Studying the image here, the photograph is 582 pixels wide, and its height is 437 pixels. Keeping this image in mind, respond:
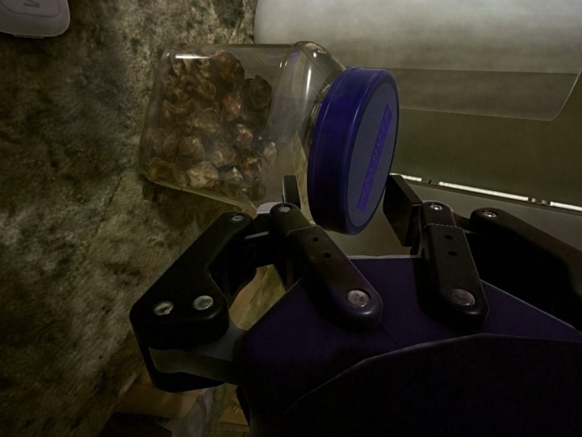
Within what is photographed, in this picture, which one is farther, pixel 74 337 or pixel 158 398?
pixel 158 398

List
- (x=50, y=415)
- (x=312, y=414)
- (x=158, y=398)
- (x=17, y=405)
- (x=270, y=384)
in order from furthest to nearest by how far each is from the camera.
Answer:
1. (x=158, y=398)
2. (x=50, y=415)
3. (x=17, y=405)
4. (x=270, y=384)
5. (x=312, y=414)

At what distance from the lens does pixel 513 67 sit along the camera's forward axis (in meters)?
0.243

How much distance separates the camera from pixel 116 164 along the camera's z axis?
0.245 m

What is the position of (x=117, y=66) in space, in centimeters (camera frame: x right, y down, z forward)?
(-12.3, -10.8, 22.8)

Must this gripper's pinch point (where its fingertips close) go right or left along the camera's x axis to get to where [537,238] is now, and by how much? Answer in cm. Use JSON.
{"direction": "right", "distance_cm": 5.6}

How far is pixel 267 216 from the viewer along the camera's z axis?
133 mm

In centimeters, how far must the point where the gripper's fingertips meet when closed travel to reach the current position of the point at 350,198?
3.0

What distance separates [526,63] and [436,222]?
0.208m

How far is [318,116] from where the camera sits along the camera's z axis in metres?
0.185

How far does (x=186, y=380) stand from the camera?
0.282 feet

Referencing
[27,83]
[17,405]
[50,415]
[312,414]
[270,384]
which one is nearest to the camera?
[312,414]

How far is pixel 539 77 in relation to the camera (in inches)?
9.48

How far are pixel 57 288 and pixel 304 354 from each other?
234 millimetres

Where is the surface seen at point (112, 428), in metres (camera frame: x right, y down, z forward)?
(-0.214, 0.252, 0.384)

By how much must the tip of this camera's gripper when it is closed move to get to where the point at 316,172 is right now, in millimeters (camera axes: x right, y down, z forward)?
(-11, -12, 15)

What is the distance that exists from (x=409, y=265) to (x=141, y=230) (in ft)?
0.805

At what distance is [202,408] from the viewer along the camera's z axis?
0.611m

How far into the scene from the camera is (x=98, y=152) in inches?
9.08

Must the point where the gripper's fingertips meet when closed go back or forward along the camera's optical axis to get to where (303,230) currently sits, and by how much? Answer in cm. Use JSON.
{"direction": "back", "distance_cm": 7.1}

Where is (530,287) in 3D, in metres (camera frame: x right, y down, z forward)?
(0.083, 0.024, 0.111)

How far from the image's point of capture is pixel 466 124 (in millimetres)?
1781

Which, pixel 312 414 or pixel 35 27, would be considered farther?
pixel 35 27

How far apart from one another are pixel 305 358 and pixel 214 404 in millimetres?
713

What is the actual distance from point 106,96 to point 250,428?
0.791ft

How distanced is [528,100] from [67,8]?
1.074 feet

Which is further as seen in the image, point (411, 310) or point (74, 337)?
point (74, 337)
